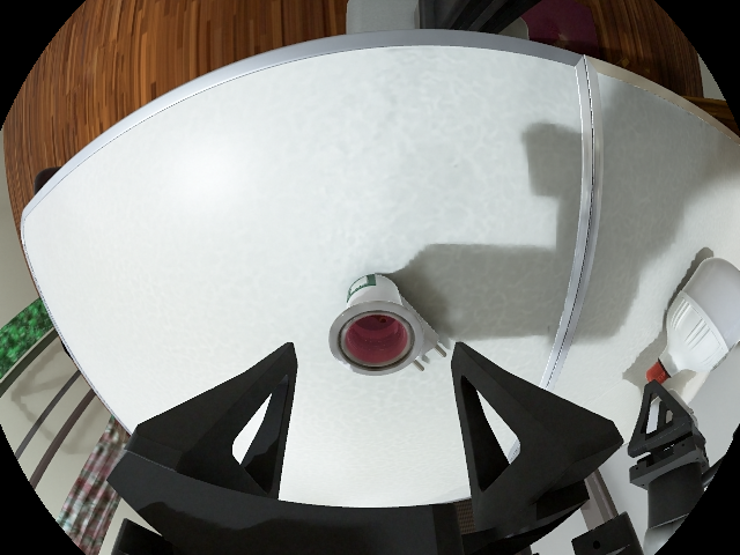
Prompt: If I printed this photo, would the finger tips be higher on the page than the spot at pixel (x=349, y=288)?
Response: No.

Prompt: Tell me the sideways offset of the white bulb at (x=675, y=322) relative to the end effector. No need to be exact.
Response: Right 12 inches.

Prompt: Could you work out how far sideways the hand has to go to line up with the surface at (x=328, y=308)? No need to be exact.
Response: Left 1 inch.

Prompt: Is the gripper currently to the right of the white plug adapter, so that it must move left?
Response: No.

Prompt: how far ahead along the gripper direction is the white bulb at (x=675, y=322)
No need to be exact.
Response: 1 inch.

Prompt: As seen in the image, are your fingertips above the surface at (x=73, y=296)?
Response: No.

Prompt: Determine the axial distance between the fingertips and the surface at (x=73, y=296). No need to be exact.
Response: 2 inches.

